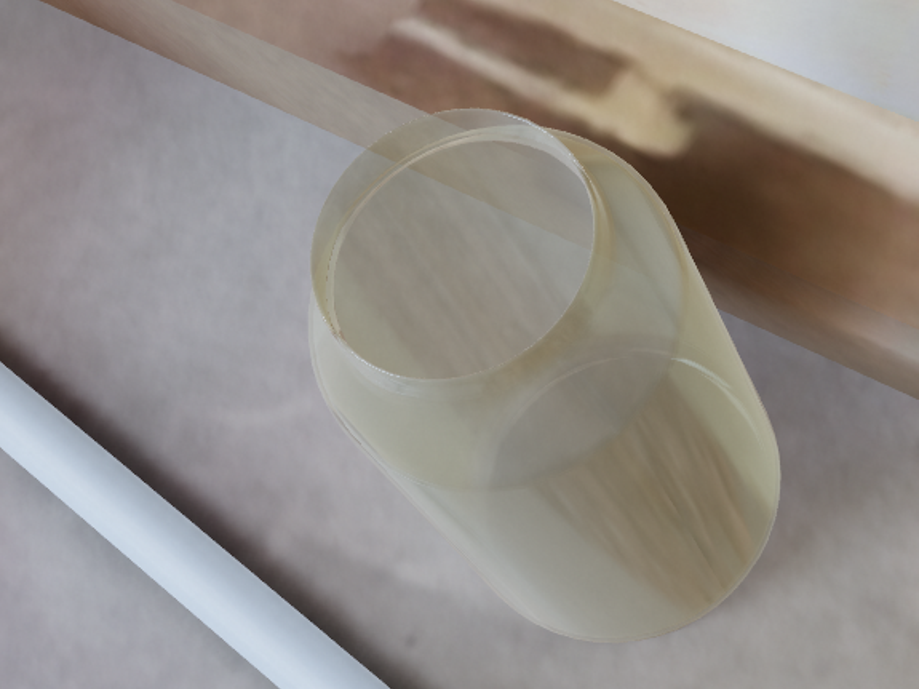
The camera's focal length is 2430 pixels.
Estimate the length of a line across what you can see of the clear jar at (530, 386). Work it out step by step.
Actual span ≈ 11.8 cm
Opposite edges: (410, 501), (683, 242)
Span in the image = √((683 - 410)² + (501 - 242)²) = 376 px
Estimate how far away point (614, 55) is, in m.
0.907
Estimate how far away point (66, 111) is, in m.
1.074
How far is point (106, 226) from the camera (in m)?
1.046
